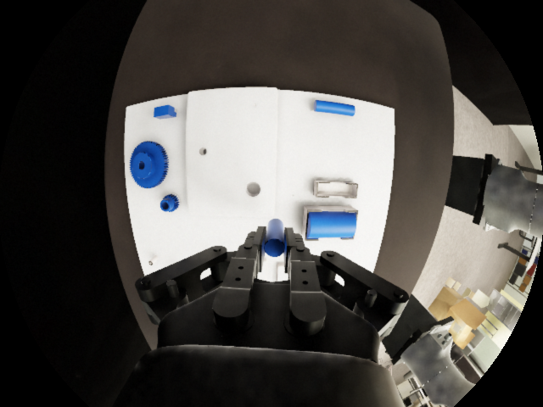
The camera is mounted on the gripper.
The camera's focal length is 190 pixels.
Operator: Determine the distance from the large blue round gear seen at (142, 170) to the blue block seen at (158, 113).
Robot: approx. 7.4 cm
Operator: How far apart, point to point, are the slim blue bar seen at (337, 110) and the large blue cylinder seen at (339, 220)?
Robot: approx. 12.9 cm
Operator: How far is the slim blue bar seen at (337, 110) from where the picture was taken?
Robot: approx. 19.2 cm
